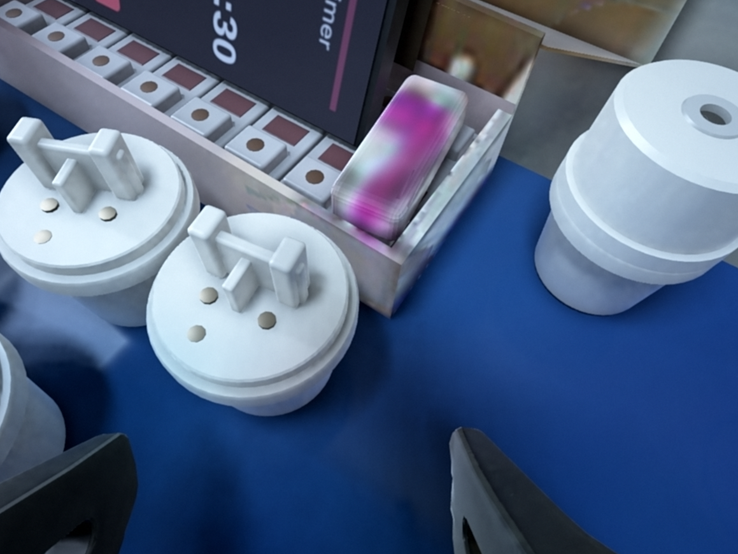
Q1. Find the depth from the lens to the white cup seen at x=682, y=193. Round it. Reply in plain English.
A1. It's 11cm away.

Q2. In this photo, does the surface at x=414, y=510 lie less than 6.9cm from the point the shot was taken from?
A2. no

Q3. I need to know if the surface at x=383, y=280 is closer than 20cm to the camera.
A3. yes

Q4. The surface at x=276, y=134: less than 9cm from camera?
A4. no

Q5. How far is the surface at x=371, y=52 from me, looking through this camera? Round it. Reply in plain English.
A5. Roughly 14cm from the viewpoint.

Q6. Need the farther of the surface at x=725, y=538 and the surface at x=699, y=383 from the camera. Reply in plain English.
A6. The surface at x=699, y=383, it's more distant.

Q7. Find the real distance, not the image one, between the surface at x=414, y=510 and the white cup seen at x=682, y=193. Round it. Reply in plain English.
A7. That's roughly 10cm.

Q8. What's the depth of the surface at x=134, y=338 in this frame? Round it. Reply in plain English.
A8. I'd estimate 15cm.

